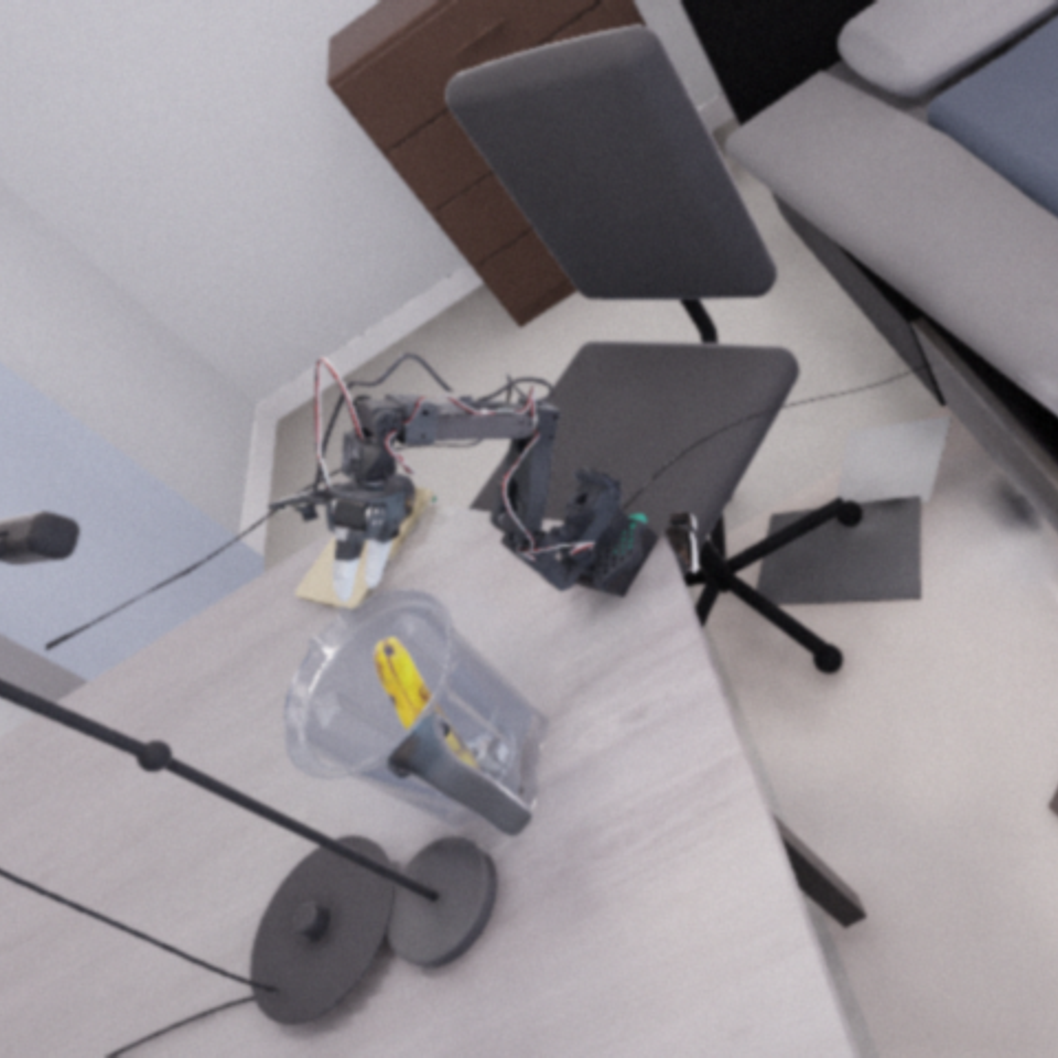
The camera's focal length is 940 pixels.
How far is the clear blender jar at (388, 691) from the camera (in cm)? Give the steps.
Real span: about 24.1 cm
Edges: (304, 659), (541, 749)
Span in pixels = sqrt((541 - 304)^2 + (749 - 659)^2) = 254 px
Distance = focal length * real span / span in pixels = 940 * 24.1 / 254 = 89.2 cm
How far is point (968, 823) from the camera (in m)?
1.439
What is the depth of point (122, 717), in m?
1.357
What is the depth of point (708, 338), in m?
1.715
